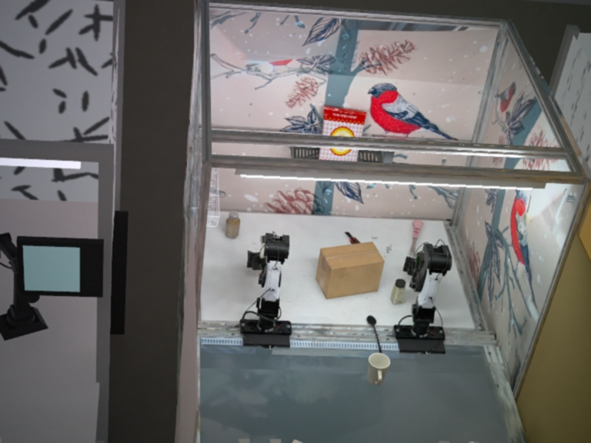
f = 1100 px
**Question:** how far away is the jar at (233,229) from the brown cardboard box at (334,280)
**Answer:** 0.54 m.

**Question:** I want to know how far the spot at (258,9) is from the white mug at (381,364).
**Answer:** 1.44 m.

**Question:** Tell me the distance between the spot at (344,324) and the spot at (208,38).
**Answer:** 1.24 m.

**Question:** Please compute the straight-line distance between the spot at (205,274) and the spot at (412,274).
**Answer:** 0.84 m.

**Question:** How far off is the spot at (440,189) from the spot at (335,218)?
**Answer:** 0.49 m.

